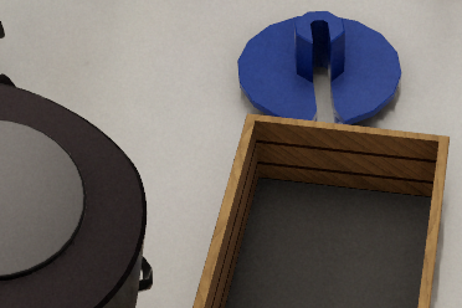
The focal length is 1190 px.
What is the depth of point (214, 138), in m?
0.506
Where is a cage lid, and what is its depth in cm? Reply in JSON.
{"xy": [373, 68], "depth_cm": 52.5}
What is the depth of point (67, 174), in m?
0.253
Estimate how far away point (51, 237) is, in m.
0.246
